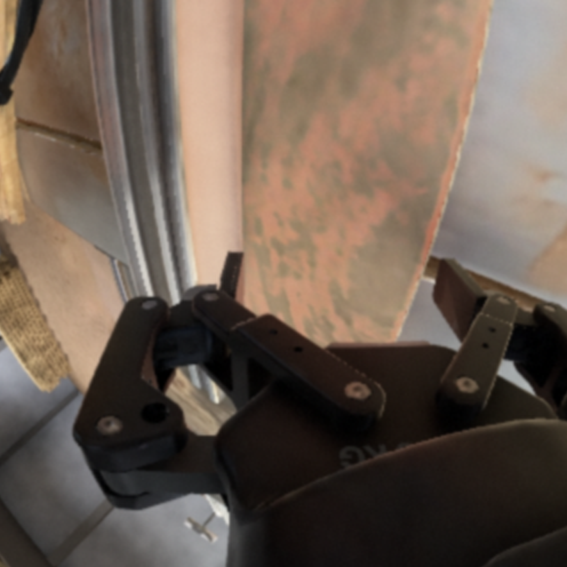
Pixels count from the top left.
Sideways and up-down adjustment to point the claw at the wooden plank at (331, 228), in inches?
Left by 0.1 inches; up by 0.5 inches
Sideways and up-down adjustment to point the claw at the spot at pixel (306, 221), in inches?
Left by 0.6 inches; up by 0.6 inches
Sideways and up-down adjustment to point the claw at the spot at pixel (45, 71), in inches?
Left by 10.8 inches; up by 4.9 inches
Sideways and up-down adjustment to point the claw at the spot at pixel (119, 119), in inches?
Left by 4.2 inches; up by 2.7 inches
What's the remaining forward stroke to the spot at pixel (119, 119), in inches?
0.8 inches
